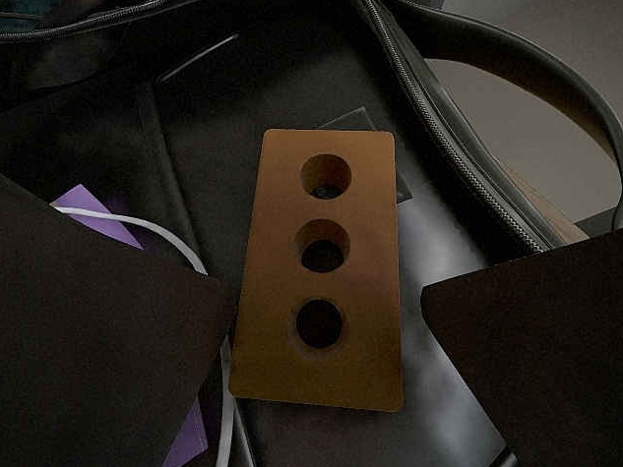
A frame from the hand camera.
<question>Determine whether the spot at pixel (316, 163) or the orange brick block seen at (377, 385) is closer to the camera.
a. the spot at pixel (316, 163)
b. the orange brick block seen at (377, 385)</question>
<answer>b</answer>
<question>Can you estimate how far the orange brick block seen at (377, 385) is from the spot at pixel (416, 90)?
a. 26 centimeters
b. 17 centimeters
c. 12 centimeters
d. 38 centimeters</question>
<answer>c</answer>
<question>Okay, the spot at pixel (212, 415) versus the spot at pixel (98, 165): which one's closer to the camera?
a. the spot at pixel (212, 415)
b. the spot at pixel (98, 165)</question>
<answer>a</answer>
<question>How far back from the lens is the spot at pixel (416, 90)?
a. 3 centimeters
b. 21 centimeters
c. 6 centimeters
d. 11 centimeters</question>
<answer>d</answer>
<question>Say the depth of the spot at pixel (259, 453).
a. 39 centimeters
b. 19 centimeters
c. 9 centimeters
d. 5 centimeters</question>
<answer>c</answer>
